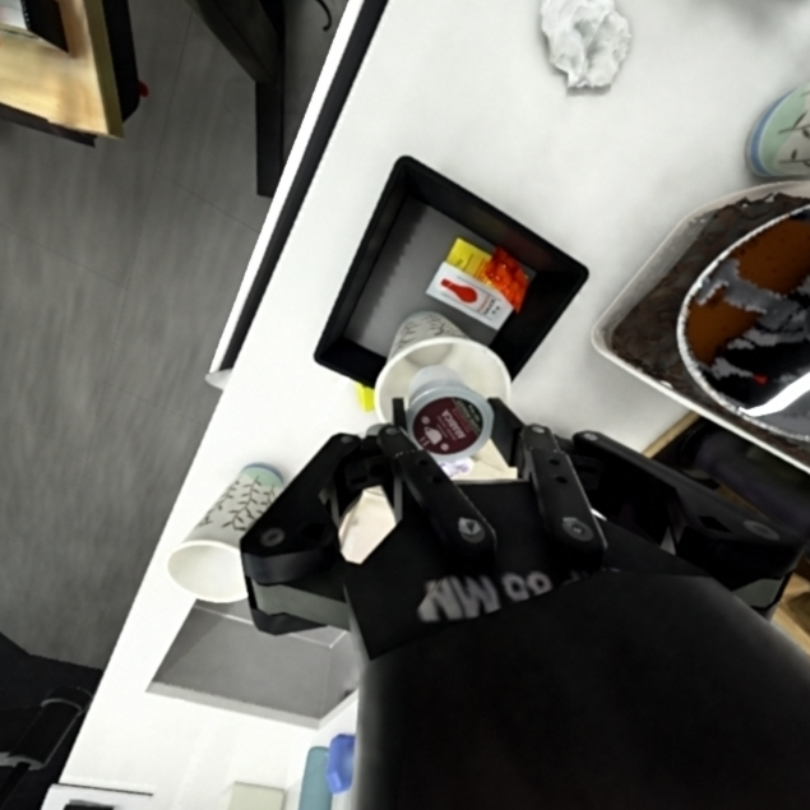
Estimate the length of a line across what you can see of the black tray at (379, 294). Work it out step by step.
Real size ~ 17.3 cm
Edge pixels: (354, 254), (530, 359)
Apparent size = sqrt((530 - 354)**2 + (359 - 254)**2) = 205 px
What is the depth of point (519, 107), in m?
0.228
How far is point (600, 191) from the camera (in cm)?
25.2
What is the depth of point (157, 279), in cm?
109.9
